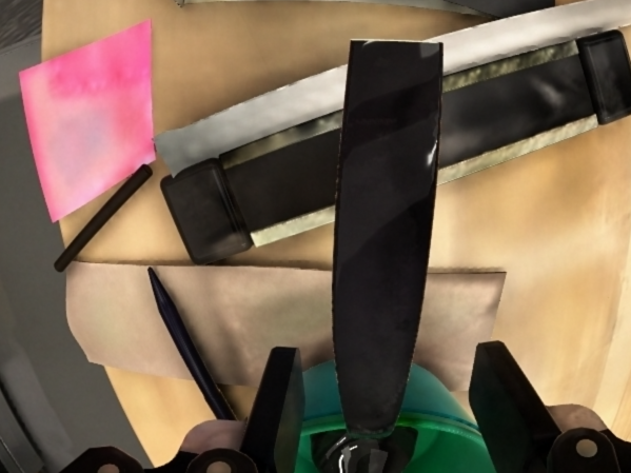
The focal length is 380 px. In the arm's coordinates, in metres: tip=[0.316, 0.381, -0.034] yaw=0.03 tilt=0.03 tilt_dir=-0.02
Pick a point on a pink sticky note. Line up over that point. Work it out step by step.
Pink sticky note: at (98, 138)
Where the gripper would land: (386, 362)
Gap right in the image: about -0.128 m
Gap up in the image: about 0.060 m
Image right, in the arm's axes = (cos(yaw), sin(yaw)) = (cos(0.03), sin(0.03)) = (1.000, 0.030)
Image up, in the arm's axes = (-sin(yaw), cos(yaw)) = (-0.030, 1.000)
Move = gap right * image right + gap up * image up = -0.128 * (1.000, 0.030) + 0.060 * (-0.030, 1.000) = (-0.130, 0.056) m
Target = tip + move = (0.316, 0.381) + (-0.130, 0.056) = (0.186, 0.437) m
Distance to move = sqrt((-0.130)^2 + 0.056^2) = 0.142 m
Lined up to begin with (within 0.02 m)? 0.142 >= 0.02, so no
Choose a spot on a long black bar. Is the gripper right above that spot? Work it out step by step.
Long black bar: at (512, 100)
Where the gripper would land: (386, 362)
Gap right in the image: about 0.055 m
Gap up in the image: about 0.074 m
Image right, in the arm's axes = (cos(yaw), sin(yaw)) = (cos(0.03), sin(0.03)) = (1.000, 0.030)
Image up, in the arm's axes = (-sin(yaw), cos(yaw)) = (-0.030, 1.000)
Move = gap right * image right + gap up * image up = 0.055 * (1.000, 0.030) + 0.074 * (-0.030, 1.000) = (0.053, 0.076) m
Target = tip + move = (0.316, 0.381) + (0.053, 0.076) = (0.369, 0.457) m
Distance to move = sqrt(0.053^2 + 0.076^2) = 0.093 m
Lined up (within 0.02 m)? 0.093 >= 0.02, so no
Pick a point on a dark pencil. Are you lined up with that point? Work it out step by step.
Dark pencil: at (66, 256)
Where the gripper would land: (386, 362)
Gap right in the image: about -0.153 m
Gap up in the image: about 0.003 m
Image right, in the arm's axes = (cos(yaw), sin(yaw)) = (cos(0.03), sin(0.03)) = (1.000, 0.030)
Image up, in the arm's axes = (-sin(yaw), cos(yaw)) = (-0.030, 1.000)
Move = gap right * image right + gap up * image up = -0.153 * (1.000, 0.030) + 0.003 * (-0.030, 1.000) = (-0.153, -0.002) m
Target = tip + move = (0.316, 0.381) + (-0.153, -0.002) = (0.163, 0.379) m
Distance to move = sqrt((-0.153)^2 + (-0.002)^2) = 0.153 m
Lined up (within 0.02 m)? 0.153 >= 0.02, so no
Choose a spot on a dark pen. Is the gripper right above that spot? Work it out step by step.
Dark pen: at (179, 337)
Where the gripper would land: (386, 362)
Gap right in the image: about -0.090 m
Gap up in the image: about -0.033 m (as if seen from straight overhead; perspective puts the point's pixel above the landing spot)
Image right, in the arm's axes = (cos(yaw), sin(yaw)) = (cos(0.03), sin(0.03)) = (1.000, 0.030)
Image up, in the arm's axes = (-sin(yaw), cos(yaw)) = (-0.030, 1.000)
Move = gap right * image right + gap up * image up = -0.090 * (1.000, 0.030) + (-0.033) * (-0.030, 1.000) = (-0.089, -0.036) m
Target = tip + move = (0.316, 0.381) + (-0.089, -0.036) = (0.227, 0.345) m
Distance to move = sqrt((-0.089)^2 + (-0.036)^2) = 0.096 m
Lined up (within 0.02 m)? 0.096 >= 0.02, so no
